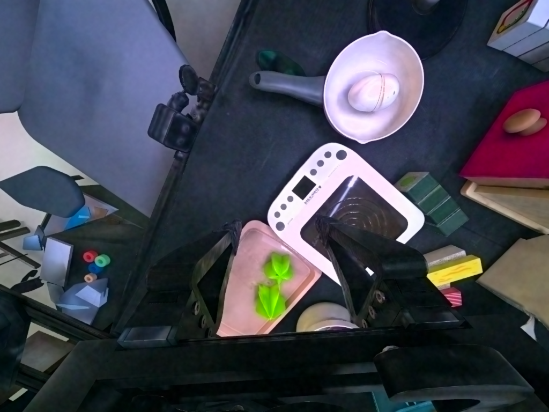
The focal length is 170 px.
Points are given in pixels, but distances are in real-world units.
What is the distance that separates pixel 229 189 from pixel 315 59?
217mm

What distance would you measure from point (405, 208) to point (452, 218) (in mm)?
63

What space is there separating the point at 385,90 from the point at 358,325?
9.37 inches

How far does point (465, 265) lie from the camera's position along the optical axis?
0.779ft

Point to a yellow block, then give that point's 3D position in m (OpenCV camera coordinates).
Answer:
[438, 272], at (0.238, 0.096, 0.241)

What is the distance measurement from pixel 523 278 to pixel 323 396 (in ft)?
1.302

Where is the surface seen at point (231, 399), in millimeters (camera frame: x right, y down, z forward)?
(-17, 77, 65)

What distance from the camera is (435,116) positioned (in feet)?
0.761

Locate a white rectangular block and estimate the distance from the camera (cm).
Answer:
(525, 44), 19.9 cm

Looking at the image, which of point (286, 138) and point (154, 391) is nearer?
point (154, 391)

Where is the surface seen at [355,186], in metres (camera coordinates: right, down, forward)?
(0.108, -0.025, 0.221)

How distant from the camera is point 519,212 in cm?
23.7

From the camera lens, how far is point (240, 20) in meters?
0.219

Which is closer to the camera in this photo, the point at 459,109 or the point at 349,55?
the point at 349,55

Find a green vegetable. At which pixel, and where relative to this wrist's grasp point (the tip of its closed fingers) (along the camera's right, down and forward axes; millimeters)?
(279, 269), offset (4, 84, 106)

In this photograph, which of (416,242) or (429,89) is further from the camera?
(416,242)

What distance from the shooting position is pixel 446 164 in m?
0.244

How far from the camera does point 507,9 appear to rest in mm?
206

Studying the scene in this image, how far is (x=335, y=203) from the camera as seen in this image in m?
0.227

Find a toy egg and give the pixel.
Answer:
[372, 96]

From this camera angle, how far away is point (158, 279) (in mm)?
68
